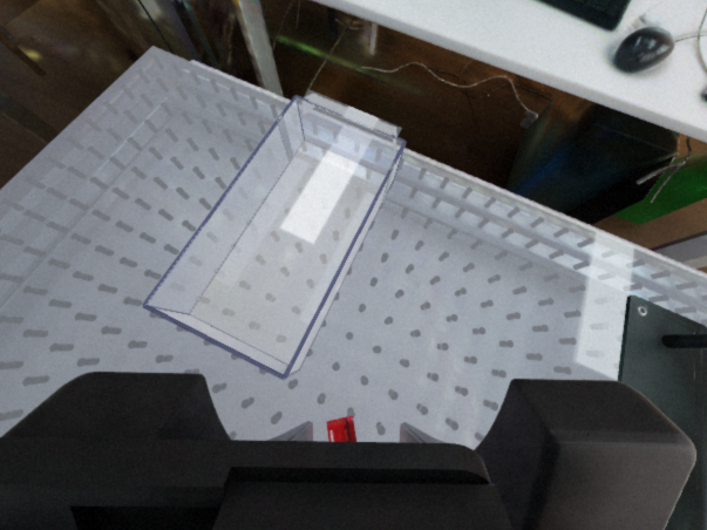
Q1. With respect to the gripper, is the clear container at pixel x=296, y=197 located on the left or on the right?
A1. left

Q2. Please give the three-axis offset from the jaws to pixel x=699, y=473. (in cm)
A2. right 25.3 centimetres, down 11.4 centimetres, forward 5.7 centimetres

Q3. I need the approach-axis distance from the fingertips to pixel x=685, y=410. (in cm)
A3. 8.2 centimetres

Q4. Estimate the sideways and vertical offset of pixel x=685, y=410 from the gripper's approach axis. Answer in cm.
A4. right 25.8 centimetres, down 8.2 centimetres

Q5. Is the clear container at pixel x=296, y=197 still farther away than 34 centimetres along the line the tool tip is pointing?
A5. no

